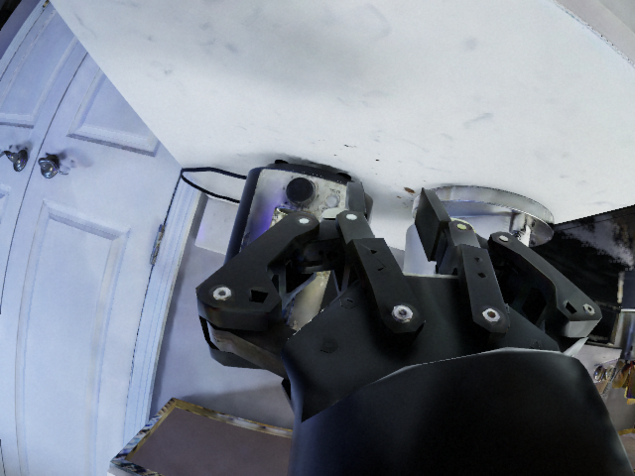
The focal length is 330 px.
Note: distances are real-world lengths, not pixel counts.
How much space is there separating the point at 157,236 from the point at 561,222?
734 mm

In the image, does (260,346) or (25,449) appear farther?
(25,449)

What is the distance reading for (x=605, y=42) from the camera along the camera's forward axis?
0.085 metres

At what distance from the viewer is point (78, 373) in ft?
2.028

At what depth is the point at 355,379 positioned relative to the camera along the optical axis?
0.067 meters

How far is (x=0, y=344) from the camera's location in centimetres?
57.1

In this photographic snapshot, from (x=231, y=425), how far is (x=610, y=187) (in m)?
0.779

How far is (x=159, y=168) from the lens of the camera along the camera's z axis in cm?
70.4

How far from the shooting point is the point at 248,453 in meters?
0.538

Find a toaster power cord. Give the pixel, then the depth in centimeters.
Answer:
(205, 191), 58.2 centimeters

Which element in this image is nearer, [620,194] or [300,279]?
[300,279]

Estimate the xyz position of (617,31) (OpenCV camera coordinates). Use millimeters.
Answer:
(146, -101, 87)

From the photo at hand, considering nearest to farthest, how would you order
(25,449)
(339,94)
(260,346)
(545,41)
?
(260,346) → (545,41) → (339,94) → (25,449)

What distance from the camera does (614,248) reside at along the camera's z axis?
306 mm

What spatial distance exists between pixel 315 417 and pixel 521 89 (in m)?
0.183

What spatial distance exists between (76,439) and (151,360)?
15.06 inches

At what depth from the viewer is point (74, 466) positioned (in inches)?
22.60

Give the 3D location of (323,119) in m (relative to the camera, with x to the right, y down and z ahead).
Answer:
(0.005, -0.093, 0.246)
